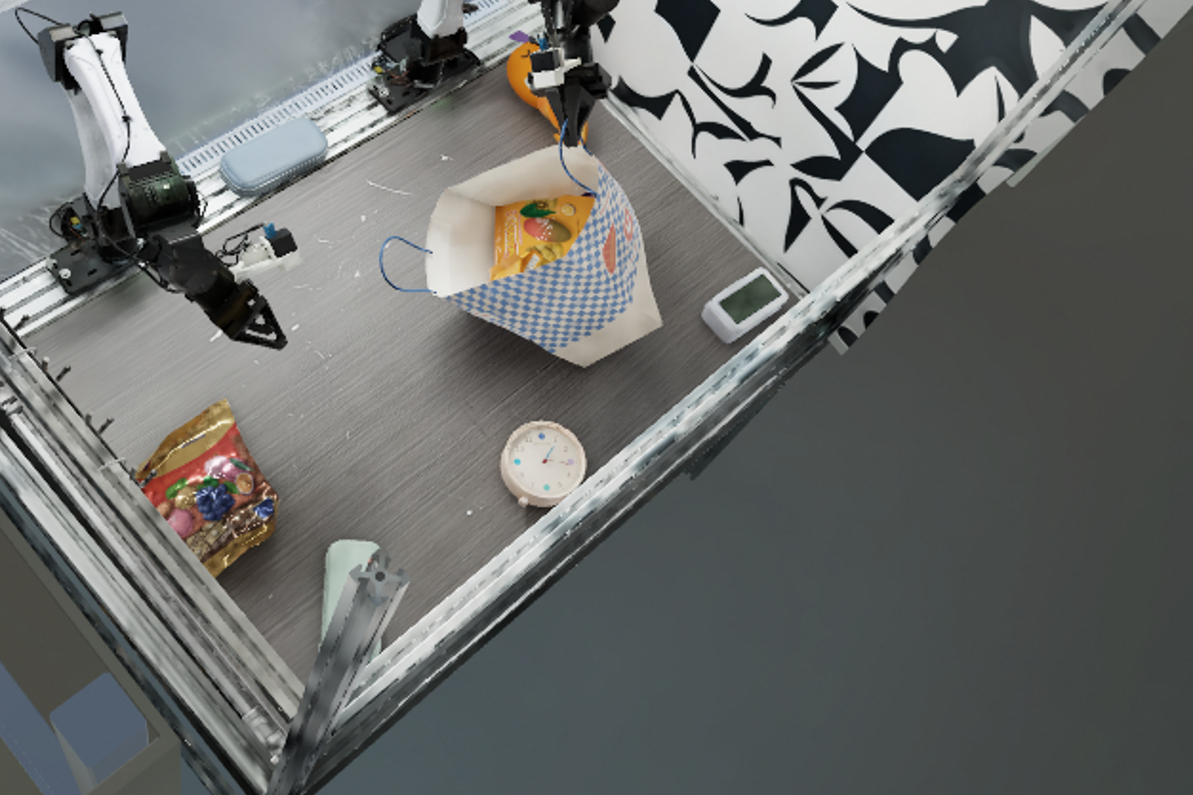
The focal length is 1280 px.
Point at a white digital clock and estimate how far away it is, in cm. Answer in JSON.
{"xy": [736, 300], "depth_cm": 210.2}
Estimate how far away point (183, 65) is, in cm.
210.9
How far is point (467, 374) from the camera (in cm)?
197.0
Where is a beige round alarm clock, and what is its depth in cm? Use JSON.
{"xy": [540, 466], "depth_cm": 189.4}
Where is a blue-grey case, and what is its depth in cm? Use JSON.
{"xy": [294, 147], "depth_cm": 203.7}
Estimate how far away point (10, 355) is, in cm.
134.6
